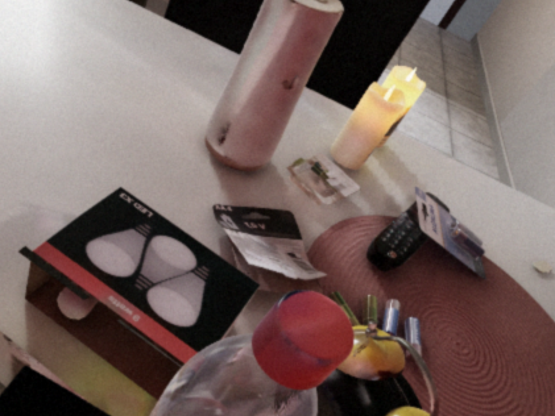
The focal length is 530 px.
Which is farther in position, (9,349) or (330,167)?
(330,167)

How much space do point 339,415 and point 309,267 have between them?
23.4 cm

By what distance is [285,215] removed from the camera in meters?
0.600

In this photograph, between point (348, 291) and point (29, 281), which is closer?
point (29, 281)

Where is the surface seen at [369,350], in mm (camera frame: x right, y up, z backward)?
(58, -92, -343)

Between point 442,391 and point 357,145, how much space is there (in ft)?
1.107

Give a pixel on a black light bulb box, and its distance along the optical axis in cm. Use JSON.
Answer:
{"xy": [161, 316], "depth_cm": 37.7}

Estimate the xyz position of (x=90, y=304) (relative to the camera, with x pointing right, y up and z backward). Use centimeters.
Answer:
(-14.9, -7.7, -40.2)

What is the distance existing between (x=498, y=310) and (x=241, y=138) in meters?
0.370

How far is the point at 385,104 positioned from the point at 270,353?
55.2 cm

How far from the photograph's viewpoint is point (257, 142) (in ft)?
2.041

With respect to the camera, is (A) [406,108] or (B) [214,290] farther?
(A) [406,108]

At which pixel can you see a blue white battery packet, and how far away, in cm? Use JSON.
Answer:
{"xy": [431, 231], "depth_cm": 67.0}

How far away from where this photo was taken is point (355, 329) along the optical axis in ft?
1.194

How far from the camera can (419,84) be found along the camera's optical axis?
2.598ft

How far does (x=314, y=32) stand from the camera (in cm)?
54.5

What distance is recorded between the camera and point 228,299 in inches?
16.40

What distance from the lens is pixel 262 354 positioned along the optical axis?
0.195m

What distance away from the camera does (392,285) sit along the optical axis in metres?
0.615

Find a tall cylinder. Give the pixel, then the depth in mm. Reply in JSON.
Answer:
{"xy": [276, 78], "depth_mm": 572}
